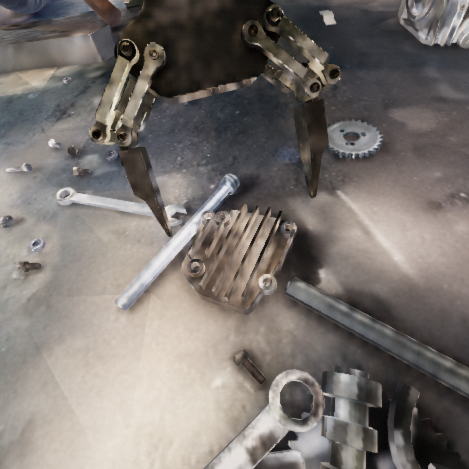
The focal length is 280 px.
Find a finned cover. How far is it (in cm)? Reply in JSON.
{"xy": [247, 261], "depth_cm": 21.2}
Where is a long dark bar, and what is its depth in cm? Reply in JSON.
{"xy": [309, 294], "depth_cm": 19.3}
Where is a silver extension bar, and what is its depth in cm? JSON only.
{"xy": [140, 283], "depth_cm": 21.7}
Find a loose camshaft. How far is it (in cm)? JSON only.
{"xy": [342, 430], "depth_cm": 13.2}
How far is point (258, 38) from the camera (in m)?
0.146
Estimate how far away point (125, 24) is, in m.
0.449
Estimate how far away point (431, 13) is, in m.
0.378
